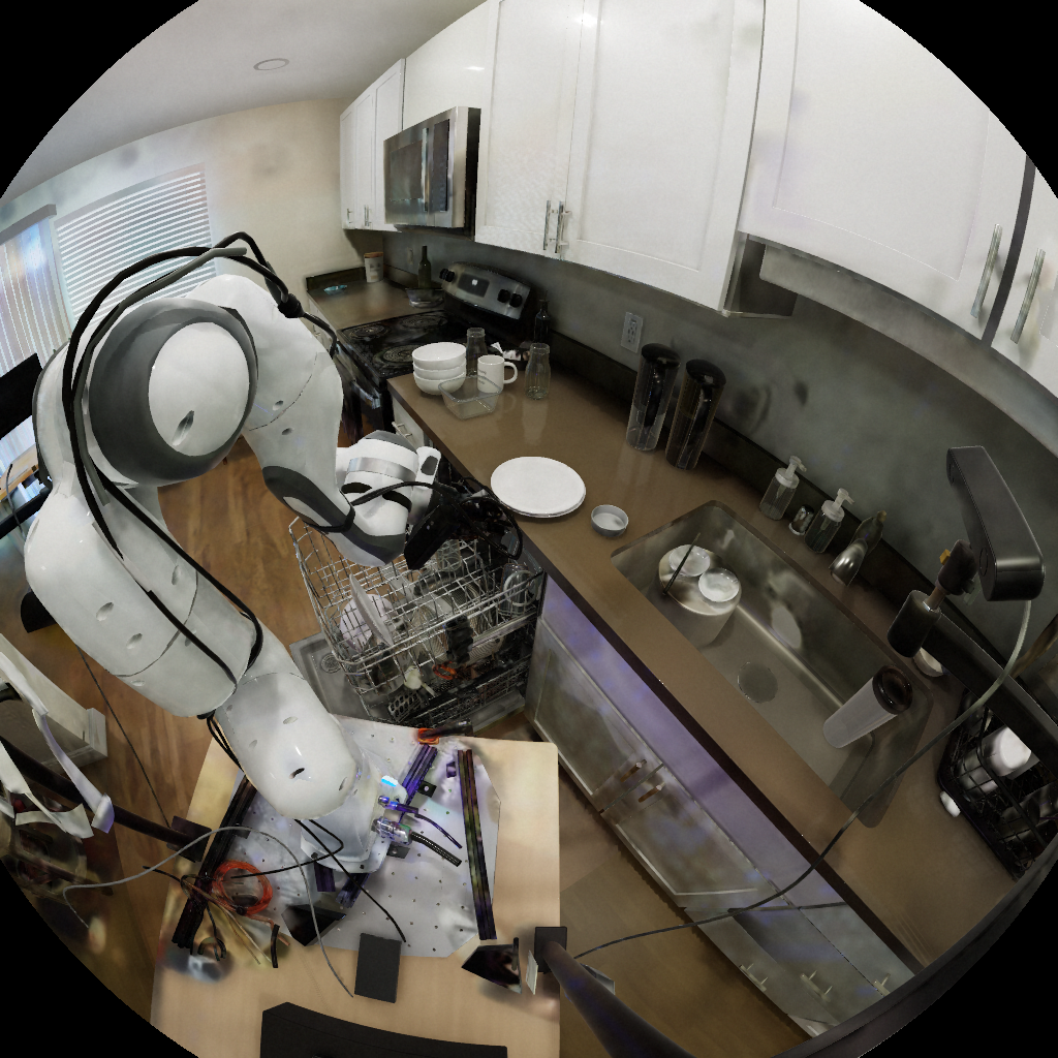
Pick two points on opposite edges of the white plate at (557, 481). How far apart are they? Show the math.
True size ≈ 20.0 cm
Edges: (491, 485), (583, 485)
Size in pixels = 583 - 491 = 92 px
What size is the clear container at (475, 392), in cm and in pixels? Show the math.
True size ≈ 16.2 cm
Edges: (445, 403), (501, 388)
Size in pixels = √((501 - 445)² + (403 - 388)²) = 58 px
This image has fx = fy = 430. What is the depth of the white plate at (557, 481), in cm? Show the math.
Depth = focal length × true size / size in pixels = 430 × 20.0 / 92 = 93.5 cm
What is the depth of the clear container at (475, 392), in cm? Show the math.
Depth = focal length × true size / size in pixels = 430 × 16.2 / 58 = 120.1 cm
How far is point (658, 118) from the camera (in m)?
0.51
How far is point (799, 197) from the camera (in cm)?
41.5
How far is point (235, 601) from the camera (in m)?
0.25
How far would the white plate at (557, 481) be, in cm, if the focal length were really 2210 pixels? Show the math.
Depth = focal length × true size / size in pixels = 2210 × 20.0 / 92 = 480.4 cm
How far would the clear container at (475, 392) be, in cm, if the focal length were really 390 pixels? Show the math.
Depth = focal length × true size / size in pixels = 390 × 16.2 / 58 = 108.9 cm
